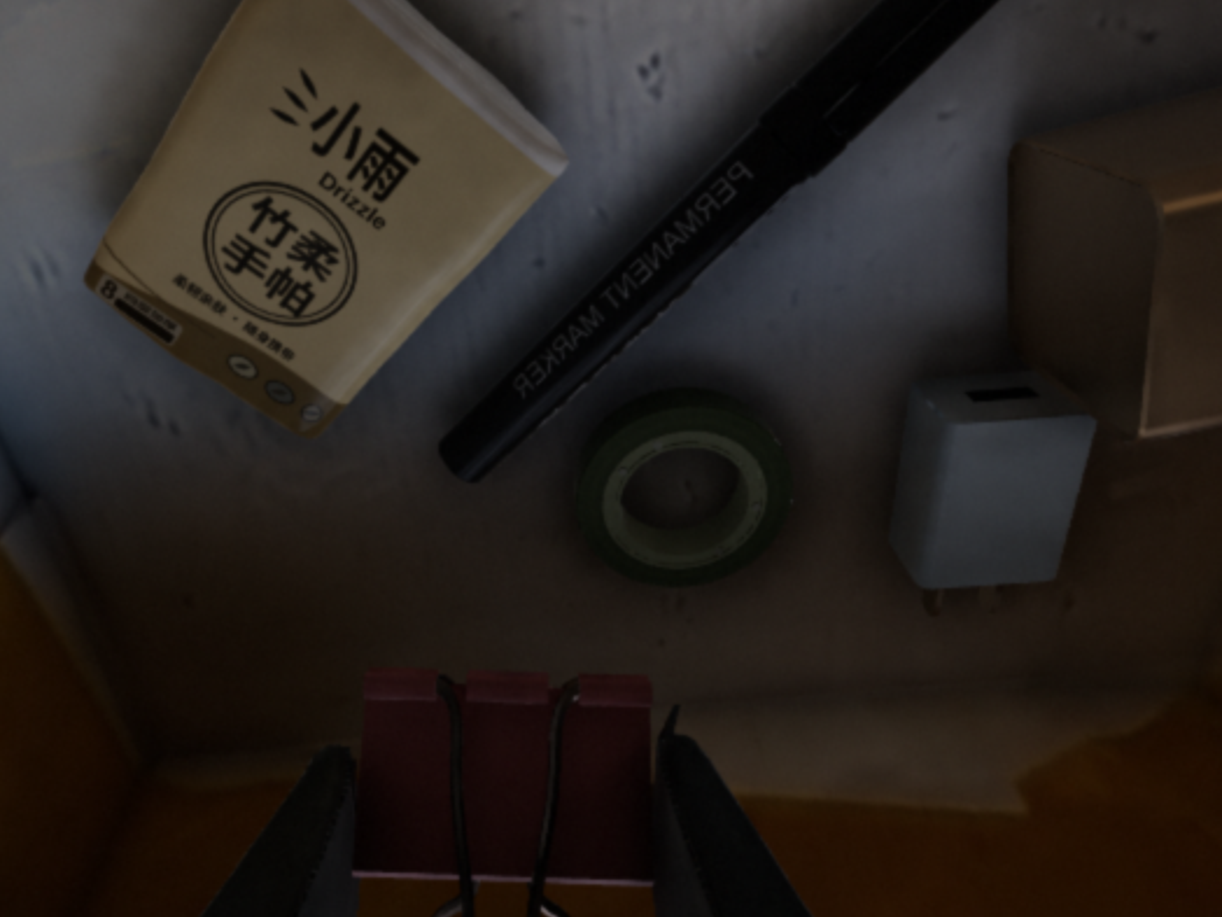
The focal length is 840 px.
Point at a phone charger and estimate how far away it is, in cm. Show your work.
Position in the image: (992, 523)
Endpoints: (977, 585), (1008, 373)
Size in pixels = sqrt((1008 - 977)**2 + (585 - 373)**2) = 214 px
Physical size ~ 4.7 cm
Distance from the camera = focal length * physical size / size in pixels = 840 * 4.7 / 214 = 18.4 cm
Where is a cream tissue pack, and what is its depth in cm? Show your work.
Position in the image: (378, 180)
Endpoints: (160, 344), (438, 32)
Size in pixels = sqrt((438 - 160)**2 + (344 - 32)**2) = 418 px
Physical size ~ 7.5 cm
Distance from the camera = focal length * physical size / size in pixels = 840 * 7.5 / 418 = 15.1 cm
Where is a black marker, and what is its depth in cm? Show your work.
Position in the image: (761, 164)
Endpoints: (452, 471), (785, 148)
Size in pixels = sqrt((785 - 452)**2 + (471 - 148)**2) = 464 px
Physical size ~ 9.0 cm
Distance from the camera = focal length * physical size / size in pixels = 840 * 9.0 / 464 = 16.3 cm
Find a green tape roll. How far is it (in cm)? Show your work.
Position in the image: (672, 568)
Endpoints: (573, 487), (792, 487)
Size in pixels = 792 - 573 = 219 px
Physical size ~ 4.8 cm
Distance from the camera = focal length * physical size / size in pixels = 840 * 4.8 / 219 = 18.4 cm
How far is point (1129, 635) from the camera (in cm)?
21.9
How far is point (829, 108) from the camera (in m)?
0.14
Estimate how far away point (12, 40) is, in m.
0.15
